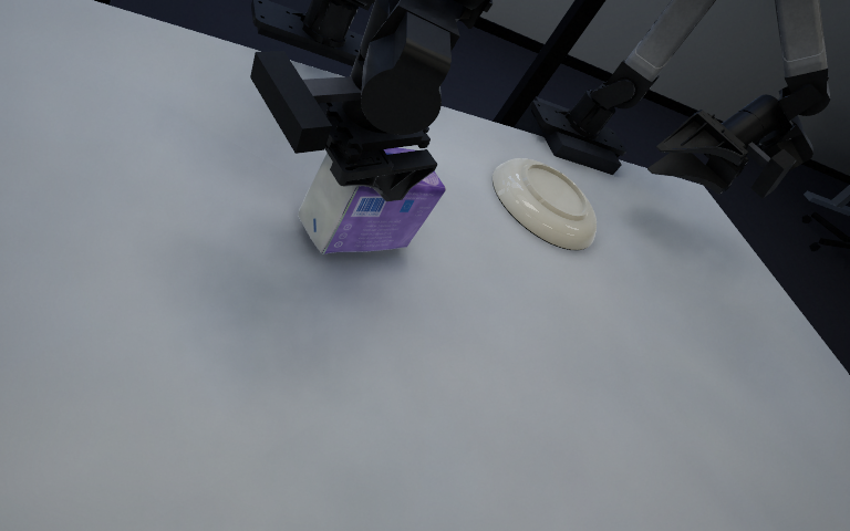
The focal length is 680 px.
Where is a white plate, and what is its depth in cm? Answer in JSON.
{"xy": [540, 197], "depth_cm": 94.8}
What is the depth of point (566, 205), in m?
0.983
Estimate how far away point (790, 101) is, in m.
1.018
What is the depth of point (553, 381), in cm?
74.5
